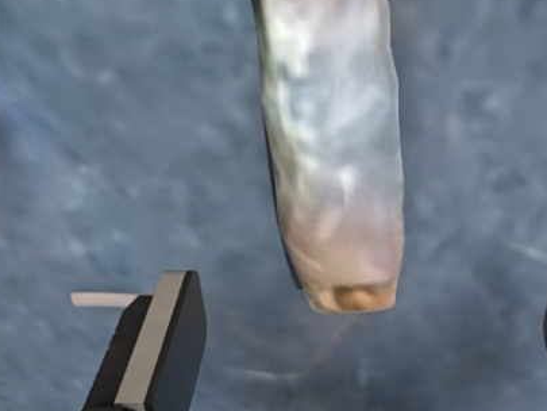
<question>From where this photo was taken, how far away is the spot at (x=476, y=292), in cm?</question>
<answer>27 centimetres.</answer>
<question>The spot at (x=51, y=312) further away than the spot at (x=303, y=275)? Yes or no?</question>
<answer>Yes.</answer>
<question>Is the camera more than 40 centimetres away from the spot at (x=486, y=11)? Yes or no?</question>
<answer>No.</answer>
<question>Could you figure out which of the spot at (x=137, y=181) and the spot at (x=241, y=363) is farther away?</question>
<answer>The spot at (x=241, y=363).</answer>
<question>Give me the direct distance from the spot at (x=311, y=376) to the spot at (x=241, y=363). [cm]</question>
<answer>3 centimetres.</answer>
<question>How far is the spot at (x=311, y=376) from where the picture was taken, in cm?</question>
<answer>31 centimetres.</answer>
